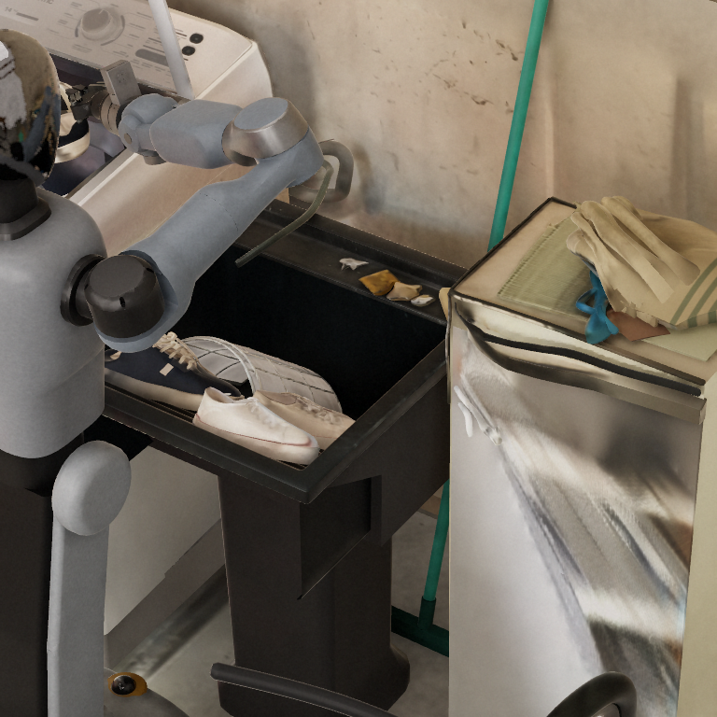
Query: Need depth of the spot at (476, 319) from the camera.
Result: 3.6 meters
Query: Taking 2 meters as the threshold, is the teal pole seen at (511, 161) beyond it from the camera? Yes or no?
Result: yes
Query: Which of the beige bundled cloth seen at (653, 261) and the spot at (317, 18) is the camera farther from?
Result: the spot at (317, 18)
